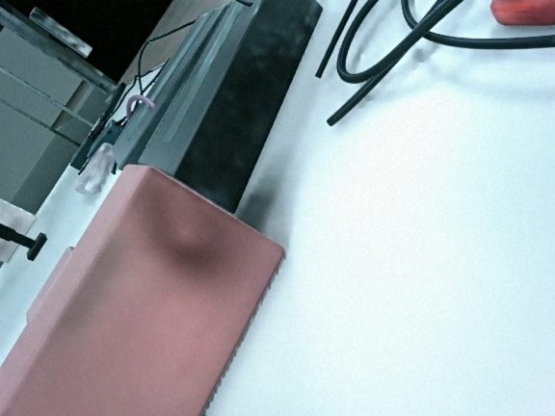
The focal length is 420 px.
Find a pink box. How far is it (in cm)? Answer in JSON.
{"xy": [133, 265], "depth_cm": 20.7}
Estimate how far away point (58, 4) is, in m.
1.44
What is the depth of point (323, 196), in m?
0.26
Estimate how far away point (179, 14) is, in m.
1.23
